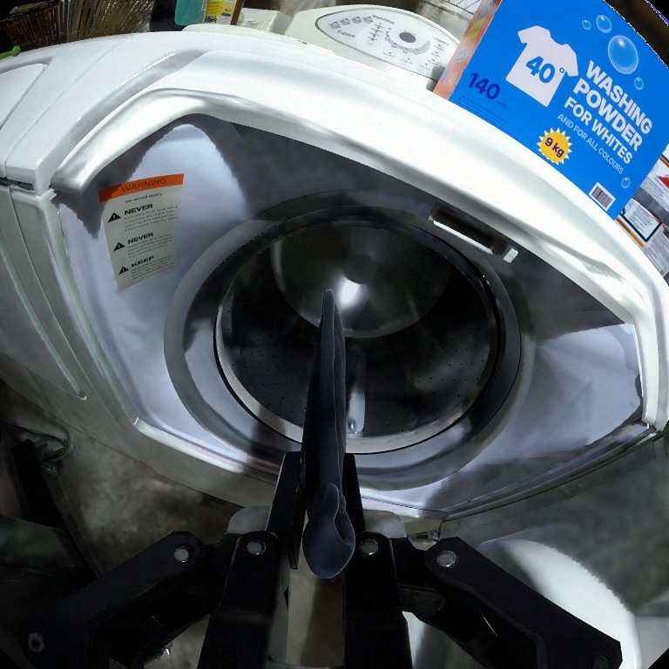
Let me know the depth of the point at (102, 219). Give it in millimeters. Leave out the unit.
181

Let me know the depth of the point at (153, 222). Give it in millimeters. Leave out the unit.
218

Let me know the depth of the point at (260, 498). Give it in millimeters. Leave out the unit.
586

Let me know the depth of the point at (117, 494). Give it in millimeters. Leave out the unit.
639

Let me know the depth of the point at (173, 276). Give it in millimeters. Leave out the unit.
288

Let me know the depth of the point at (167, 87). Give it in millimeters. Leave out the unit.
159

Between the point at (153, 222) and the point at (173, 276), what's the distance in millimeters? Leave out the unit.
79

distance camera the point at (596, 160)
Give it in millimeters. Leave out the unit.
251

